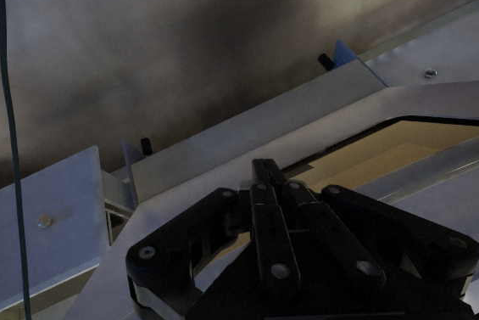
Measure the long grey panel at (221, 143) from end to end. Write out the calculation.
Actual size ≈ 71.8 cm
Endpoints: (134, 184), (371, 73)
Size in pixels = √((371 − 134)² + (184 − 73)²) = 262 px
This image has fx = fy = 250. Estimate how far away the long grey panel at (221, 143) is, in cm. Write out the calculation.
Depth = focal length × actual size ÷ size in pixels = 250 × 71.8 ÷ 262 = 68.5 cm
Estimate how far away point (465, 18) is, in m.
0.784
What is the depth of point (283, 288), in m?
0.068
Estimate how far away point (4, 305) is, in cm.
49.6
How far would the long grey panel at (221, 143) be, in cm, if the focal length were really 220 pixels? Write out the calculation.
Depth = focal length × actual size ÷ size in pixels = 220 × 71.8 ÷ 262 = 60.3 cm
